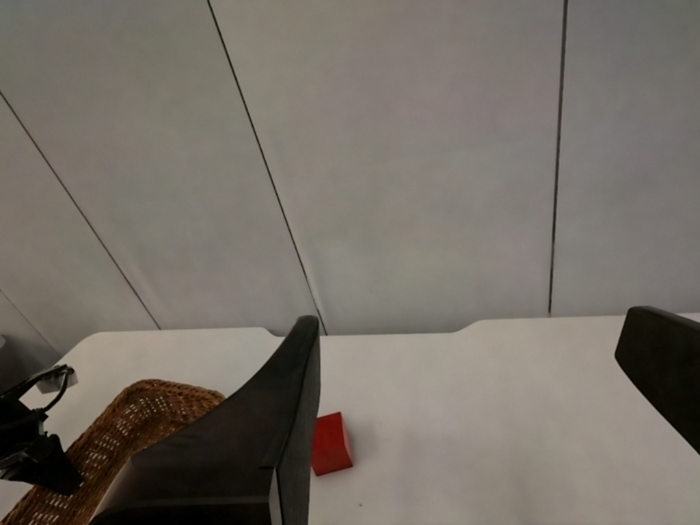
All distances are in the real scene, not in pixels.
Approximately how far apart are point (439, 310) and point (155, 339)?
2.040 feet

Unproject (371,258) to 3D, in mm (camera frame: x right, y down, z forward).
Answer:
(36, -7, 620)

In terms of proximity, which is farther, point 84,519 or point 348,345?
point 348,345

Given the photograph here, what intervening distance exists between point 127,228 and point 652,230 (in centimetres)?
85.0

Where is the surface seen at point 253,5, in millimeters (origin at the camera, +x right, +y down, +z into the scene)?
(-119, -315, 453)

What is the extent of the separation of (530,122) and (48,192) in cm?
81.5

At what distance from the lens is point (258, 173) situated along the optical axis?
22.74 inches

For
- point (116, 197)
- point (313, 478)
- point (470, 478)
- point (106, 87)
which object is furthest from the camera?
point (116, 197)

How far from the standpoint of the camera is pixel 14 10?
1.679ft

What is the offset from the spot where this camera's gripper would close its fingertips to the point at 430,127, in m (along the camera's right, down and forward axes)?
(0.065, -0.202, 0.365)

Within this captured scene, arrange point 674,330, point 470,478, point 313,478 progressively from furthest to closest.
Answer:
point 313,478
point 470,478
point 674,330

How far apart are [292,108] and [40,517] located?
1.930 feet

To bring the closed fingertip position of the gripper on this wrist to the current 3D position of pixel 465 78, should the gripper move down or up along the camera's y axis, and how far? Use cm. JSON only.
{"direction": "up", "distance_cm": 24.6}

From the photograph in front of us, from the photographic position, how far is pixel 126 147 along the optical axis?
0.60 m

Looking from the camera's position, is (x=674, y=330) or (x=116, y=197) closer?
(x=674, y=330)

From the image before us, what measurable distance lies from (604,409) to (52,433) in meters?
0.87

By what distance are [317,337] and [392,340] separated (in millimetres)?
566

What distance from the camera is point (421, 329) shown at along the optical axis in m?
0.68

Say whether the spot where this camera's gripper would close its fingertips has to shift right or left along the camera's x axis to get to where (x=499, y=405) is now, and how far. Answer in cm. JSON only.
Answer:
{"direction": "right", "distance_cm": 16.1}

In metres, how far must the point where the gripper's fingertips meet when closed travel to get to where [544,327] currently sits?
0.55

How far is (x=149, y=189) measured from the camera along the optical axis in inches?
25.02

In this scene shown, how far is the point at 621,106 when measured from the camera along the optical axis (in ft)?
1.41

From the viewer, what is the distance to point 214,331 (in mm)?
797

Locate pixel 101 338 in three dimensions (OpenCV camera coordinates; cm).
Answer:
(-59.0, 18.1, 87.8)

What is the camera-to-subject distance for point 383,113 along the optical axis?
1.606 feet

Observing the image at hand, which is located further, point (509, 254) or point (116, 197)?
point (116, 197)

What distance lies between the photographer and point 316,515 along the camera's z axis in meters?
0.43
